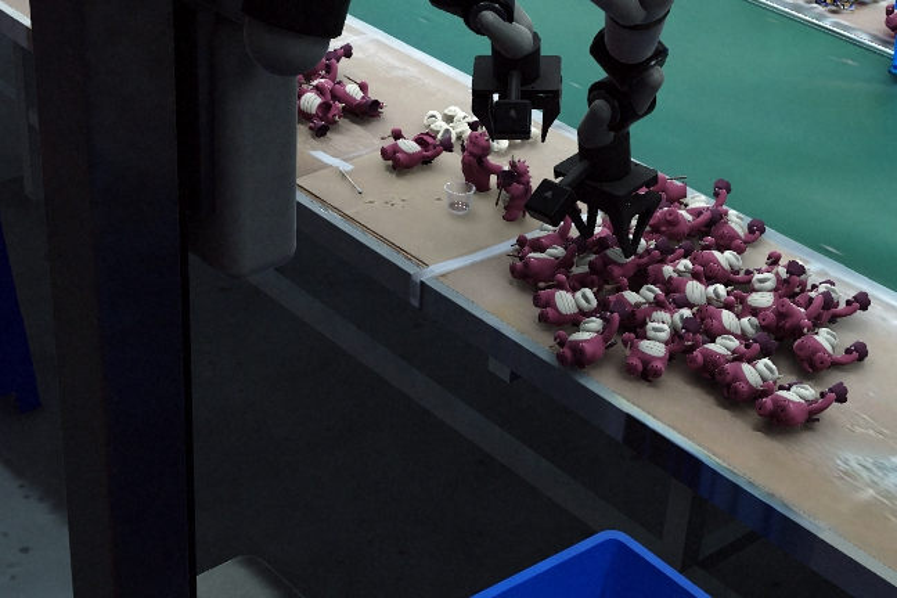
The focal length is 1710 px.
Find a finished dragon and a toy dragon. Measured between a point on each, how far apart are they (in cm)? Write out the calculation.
Finished dragon: pixel (609, 269), depth ~ 192.1 cm
Toy dragon: pixel (395, 151), depth ~ 221.8 cm
Difference across the image ~ 28.4 cm
Depth difference = 221.8 - 192.1 = 29.7 cm
Straight-line distance = sqrt(difference across the image**2 + depth difference**2) = sqrt(28.4**2 + 29.7**2) = 41.1 cm
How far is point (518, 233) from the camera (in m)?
2.093
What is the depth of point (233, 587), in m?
2.346
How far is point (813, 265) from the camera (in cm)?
205.4
